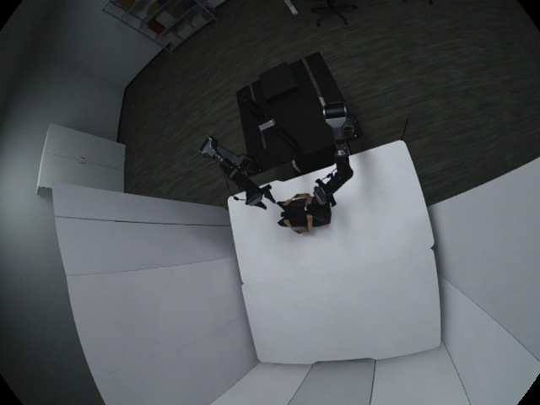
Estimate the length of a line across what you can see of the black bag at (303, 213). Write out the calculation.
True size ≈ 21.1 cm
Opposite edges: (300, 194), (306, 231)
Apparent size = sqrt((306 - 300)^2 + (231 - 194)^2) = 37 px
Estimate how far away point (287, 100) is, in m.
1.373
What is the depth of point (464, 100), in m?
1.358
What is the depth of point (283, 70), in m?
1.339
